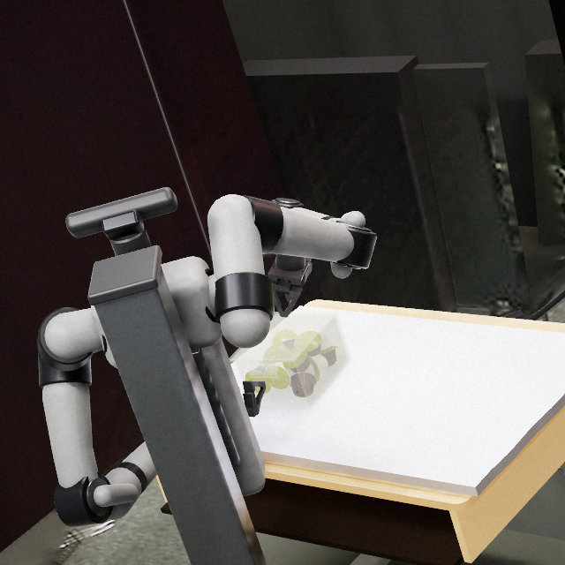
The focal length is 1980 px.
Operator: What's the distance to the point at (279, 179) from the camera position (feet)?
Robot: I'd say 17.3 ft.
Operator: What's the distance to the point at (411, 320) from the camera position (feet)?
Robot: I'd say 13.2 ft.
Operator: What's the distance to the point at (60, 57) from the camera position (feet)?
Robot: I'd say 15.8 ft.
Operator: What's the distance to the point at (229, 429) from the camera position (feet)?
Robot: I'd say 10.7 ft.
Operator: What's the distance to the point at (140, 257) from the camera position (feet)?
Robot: I'd say 10.1 ft.
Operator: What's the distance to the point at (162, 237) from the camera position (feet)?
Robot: I'd say 16.7 ft.
